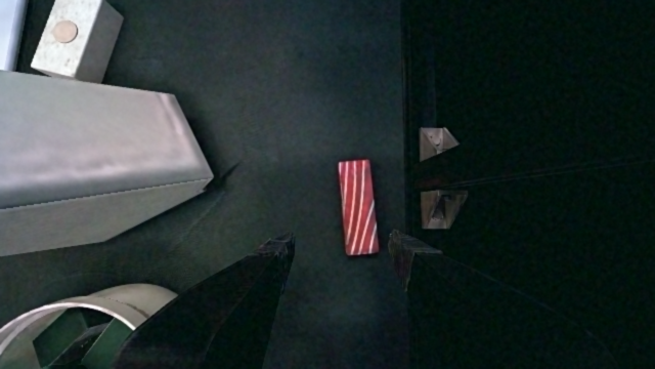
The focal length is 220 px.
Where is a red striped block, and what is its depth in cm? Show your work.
Location: (358, 179)
Edge pixels: (354, 161), (362, 254)
Size in pixels = √((362 − 354)² + (254 − 161)²) = 93 px
Actual size ≈ 7.5 cm
Distance = focal length × actual size / size in pixels = 220 × 7.5 / 93 = 17.7 cm
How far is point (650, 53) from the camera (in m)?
0.07
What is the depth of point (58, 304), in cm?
12.7
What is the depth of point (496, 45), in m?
0.12
